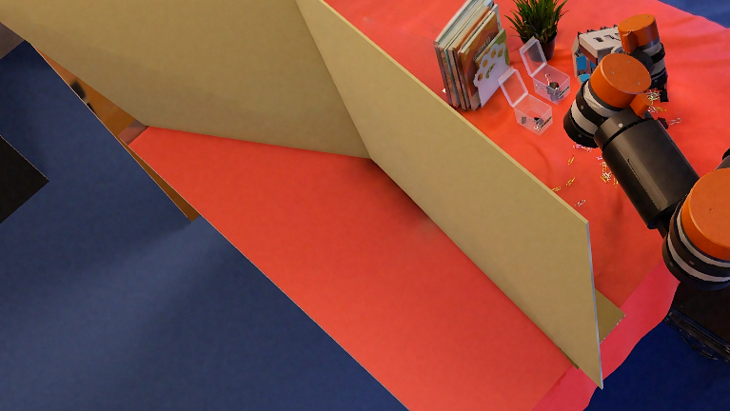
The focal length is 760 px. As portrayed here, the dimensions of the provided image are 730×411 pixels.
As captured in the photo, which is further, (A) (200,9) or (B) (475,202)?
(A) (200,9)

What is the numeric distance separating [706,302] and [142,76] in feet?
4.874

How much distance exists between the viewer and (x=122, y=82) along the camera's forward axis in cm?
194.1

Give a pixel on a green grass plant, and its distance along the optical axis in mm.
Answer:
[542,16], 1817 mm

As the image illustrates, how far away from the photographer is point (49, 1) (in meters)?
1.664

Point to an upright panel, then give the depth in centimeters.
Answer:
[503, 213], 124.2 centimeters

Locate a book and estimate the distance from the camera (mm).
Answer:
(440,39), 1756 mm

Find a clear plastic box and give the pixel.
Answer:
(534, 67)

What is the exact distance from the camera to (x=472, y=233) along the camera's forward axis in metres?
1.510

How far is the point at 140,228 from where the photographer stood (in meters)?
3.032

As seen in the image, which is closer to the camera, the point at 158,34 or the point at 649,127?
the point at 649,127

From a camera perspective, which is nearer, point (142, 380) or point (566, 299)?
point (566, 299)

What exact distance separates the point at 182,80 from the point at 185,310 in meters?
1.184

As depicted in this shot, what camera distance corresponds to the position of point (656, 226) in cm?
120.4

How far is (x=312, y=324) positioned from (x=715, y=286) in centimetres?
162.4

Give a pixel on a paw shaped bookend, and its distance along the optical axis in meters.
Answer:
[495,73], 1.882 meters

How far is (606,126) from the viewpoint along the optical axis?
123.6 cm

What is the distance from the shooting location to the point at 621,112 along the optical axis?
4.025 ft

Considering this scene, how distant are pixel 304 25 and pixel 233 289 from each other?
141.5 centimetres

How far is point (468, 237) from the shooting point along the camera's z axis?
1.560 m

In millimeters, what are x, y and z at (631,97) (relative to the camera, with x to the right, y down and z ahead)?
(426, -173, 1216)

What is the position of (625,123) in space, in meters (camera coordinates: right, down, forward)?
(0.417, -0.132, 1.219)
